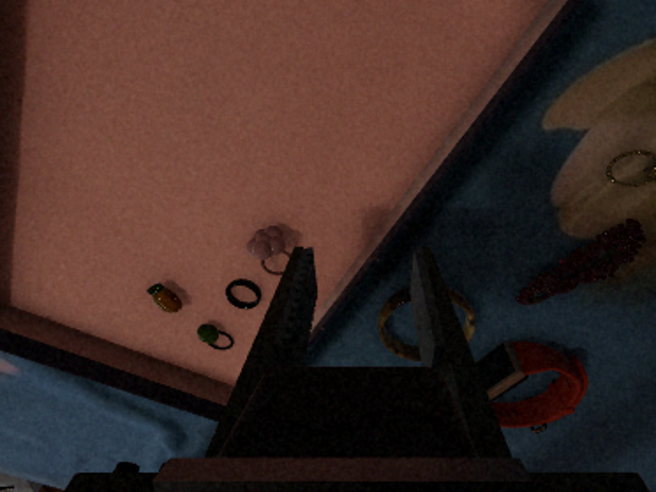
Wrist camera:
Is the orange ring located at (175,302) more remote from the camera than the surface at (307,200)?
(1) No
(2) Yes
2
Is the pink bead ring located at (267,240) more remote from the camera than the orange smartwatch located at (492,372)?
(1) Yes
(2) No
2
Is the surface at (536,401) more remote from the camera than the dark red beaded bracelet located at (542,284)?
(1) Yes
(2) No
1
Is the brown mottled bangle located at (402,298) more remote from the camera than the surface at (457,348)?
(1) No
(2) Yes
2
Is the surface at (626,224) more remote from the camera than the surface at (272,380)?
(1) Yes
(2) No
1
Is the surface at (13,131) more remote from the camera than the surface at (367,80)?
(1) Yes
(2) No
1
distance from the orange smartwatch located at (492,372) to the pink bead ring located at (267,240)?
(1) 0.238 metres
(2) 0.169 metres
2
